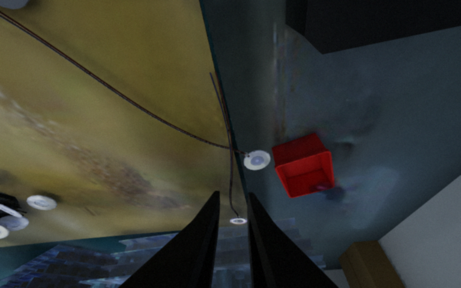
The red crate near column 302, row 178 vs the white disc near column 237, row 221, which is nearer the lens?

The white disc

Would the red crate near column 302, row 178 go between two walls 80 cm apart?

Yes

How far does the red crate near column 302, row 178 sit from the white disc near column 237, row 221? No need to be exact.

131 cm

